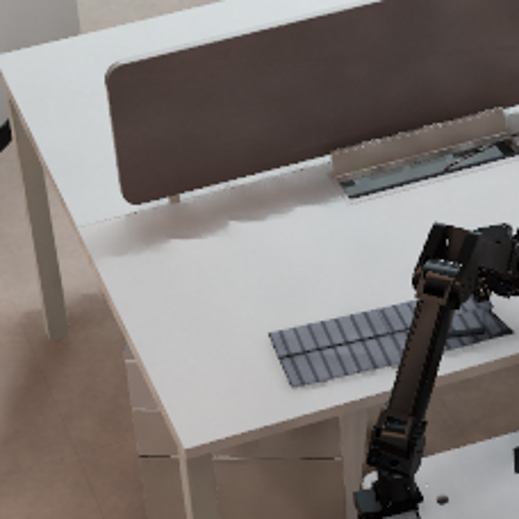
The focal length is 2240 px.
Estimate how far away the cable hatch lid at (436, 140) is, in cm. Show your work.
Actual size ≈ 36.8 cm
Endpoints: (332, 168), (504, 123)
Size in the image = √((504 − 332)² + (168 − 123)²) = 178 px
Depth = focal length × actual size / size in the image = 2240 × 36.8 / 178 = 463.1 cm
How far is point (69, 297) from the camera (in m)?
5.398
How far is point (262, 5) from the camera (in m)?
4.983
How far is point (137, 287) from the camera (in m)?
4.168
